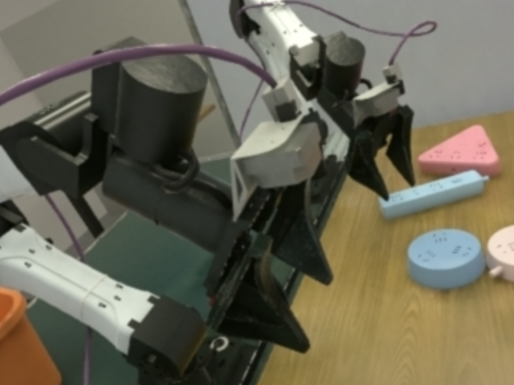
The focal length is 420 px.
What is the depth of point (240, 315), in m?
0.32
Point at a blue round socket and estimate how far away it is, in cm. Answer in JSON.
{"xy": [440, 251], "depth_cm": 60.7}
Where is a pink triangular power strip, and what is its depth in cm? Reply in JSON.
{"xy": [476, 147], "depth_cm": 79.7}
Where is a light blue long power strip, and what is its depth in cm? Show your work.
Pixel: (410, 196)
Edge pixels: (380, 209), (488, 178)
Size in pixels = sqrt((488 - 380)^2 + (209 - 178)^2) = 112 px
Real size: about 19.2 cm
Distance = focal length * real size / size in pixels = 420 * 19.2 / 112 = 72.0 cm
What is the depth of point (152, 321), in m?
0.47
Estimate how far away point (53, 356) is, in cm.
78.3
